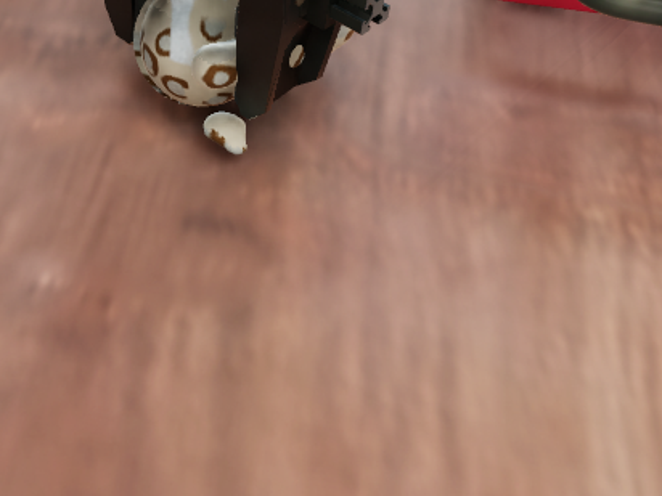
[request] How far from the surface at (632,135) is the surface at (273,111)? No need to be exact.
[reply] It comes to 10 cm.
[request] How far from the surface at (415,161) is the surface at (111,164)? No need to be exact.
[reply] It comes to 8 cm.
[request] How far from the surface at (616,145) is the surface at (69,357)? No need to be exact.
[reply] It comes to 16 cm.
